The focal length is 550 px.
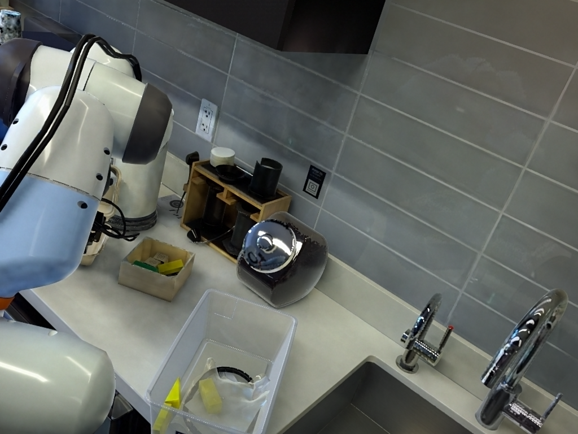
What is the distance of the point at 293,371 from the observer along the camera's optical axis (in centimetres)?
114.9

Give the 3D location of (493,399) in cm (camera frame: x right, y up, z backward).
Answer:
(42.2, -37.6, -113.3)

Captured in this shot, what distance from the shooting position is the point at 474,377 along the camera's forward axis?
1.229m

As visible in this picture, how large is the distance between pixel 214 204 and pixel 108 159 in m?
0.894

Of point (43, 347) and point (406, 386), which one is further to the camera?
point (406, 386)

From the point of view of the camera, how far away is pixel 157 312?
1.199 metres

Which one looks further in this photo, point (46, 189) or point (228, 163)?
point (228, 163)

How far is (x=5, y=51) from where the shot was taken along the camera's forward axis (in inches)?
24.08

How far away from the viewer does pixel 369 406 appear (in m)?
1.309

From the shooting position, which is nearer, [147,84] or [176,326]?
[147,84]

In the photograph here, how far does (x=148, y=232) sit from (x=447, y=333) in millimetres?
802

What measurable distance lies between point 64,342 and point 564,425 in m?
1.035

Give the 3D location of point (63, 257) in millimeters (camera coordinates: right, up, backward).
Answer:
(-223, -40, -541)

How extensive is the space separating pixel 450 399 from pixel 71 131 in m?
0.999

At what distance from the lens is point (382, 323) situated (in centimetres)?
134.7

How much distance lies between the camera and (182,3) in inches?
42.60

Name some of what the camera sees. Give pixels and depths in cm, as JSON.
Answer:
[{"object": "yellow block", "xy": [174, 402], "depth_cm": 95.6}, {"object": "light wooden box", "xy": [150, 278], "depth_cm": 122.0}, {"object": "small faucet", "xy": [419, 345], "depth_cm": 121.6}, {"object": "large faucet spout", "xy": [556, 302], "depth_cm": 91.9}]

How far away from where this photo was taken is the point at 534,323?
0.892 metres
